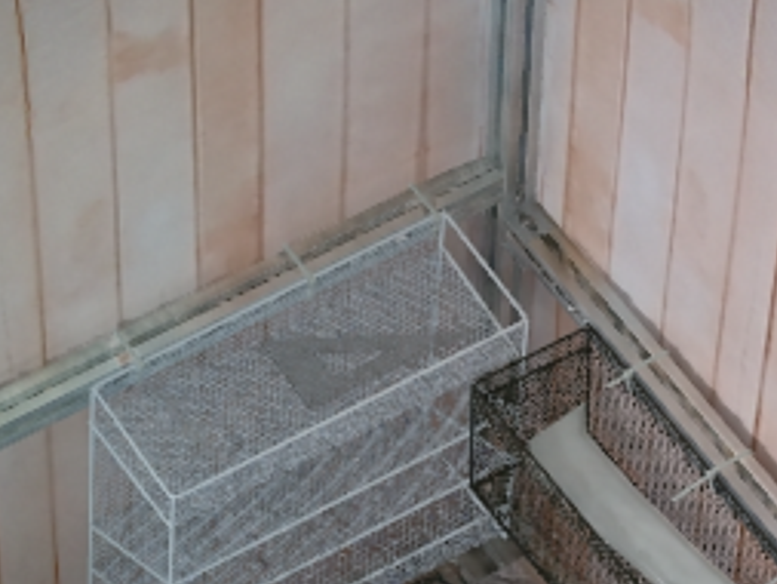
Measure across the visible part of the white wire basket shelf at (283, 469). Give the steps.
True size ~ 39.8 cm
Edge pixels: (89, 570), (527, 342)
Size in the image = sqrt((527 - 89)**2 + (570 - 342)**2) = 494 px
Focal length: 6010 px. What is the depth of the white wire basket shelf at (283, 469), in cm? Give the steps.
Depth = focal length * true size / size in the image = 6010 * 39.8 / 494 = 484.2 cm
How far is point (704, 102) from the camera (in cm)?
436.8
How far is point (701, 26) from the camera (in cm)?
431.0
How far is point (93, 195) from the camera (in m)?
4.391
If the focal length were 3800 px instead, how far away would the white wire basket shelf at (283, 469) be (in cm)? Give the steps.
Depth = focal length * true size / size in the image = 3800 * 39.8 / 494 = 306.2 cm
